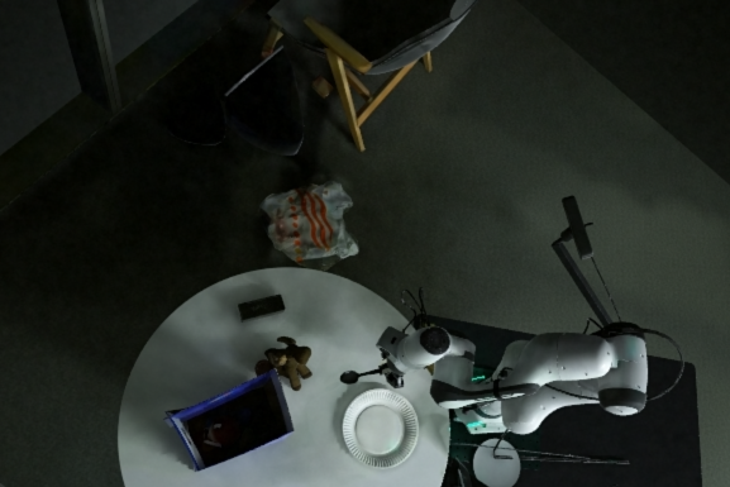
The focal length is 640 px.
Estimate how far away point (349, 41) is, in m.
3.08
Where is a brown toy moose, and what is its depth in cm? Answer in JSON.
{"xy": [297, 361], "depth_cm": 164.9}
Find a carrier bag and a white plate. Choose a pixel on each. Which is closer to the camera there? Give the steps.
Carrier bag: at (297, 234), depth ≈ 294.9 cm
White plate: at (383, 415), depth ≈ 185.0 cm
Comparison: 185.0 < 294.9
Answer: white plate
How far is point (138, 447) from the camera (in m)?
1.63
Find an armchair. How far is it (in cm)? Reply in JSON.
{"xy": [361, 41], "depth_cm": 310.8}
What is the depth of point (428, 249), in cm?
326.4
